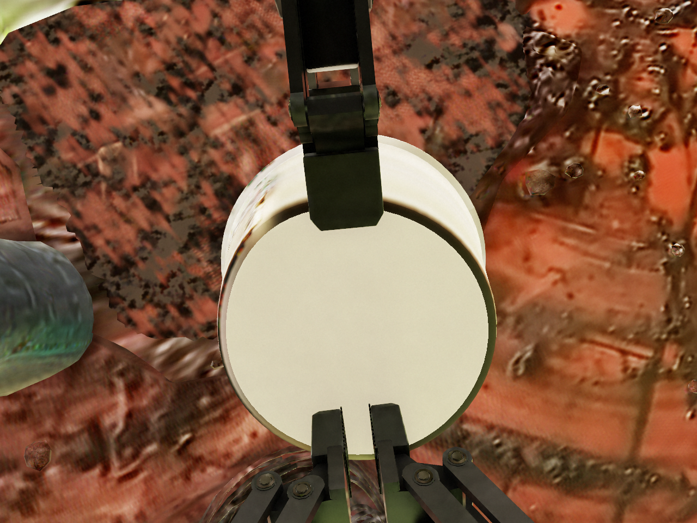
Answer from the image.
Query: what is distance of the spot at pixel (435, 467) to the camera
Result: 0.150 m
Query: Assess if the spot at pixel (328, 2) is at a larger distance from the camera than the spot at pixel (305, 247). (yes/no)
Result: No
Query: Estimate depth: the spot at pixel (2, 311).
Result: 0.181 m
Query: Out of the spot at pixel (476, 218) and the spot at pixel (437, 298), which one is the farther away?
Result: The spot at pixel (476, 218)
